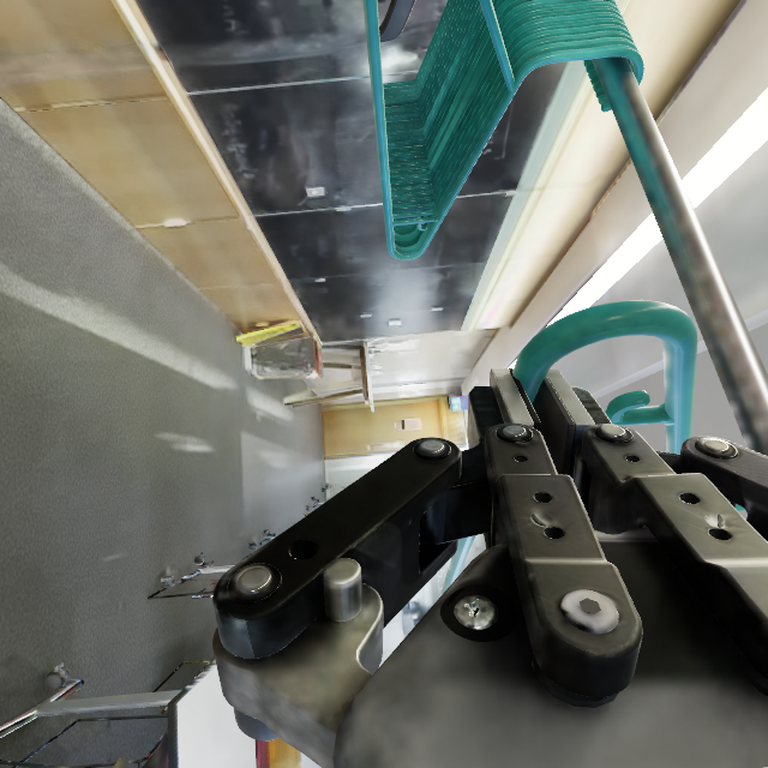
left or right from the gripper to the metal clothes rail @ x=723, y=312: right
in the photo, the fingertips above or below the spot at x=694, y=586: above
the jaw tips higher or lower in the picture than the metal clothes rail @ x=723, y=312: lower
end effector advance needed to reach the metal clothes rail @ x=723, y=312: 20.9 centimetres
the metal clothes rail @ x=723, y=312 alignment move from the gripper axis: 17.4 centimetres right, 3.4 centimetres down
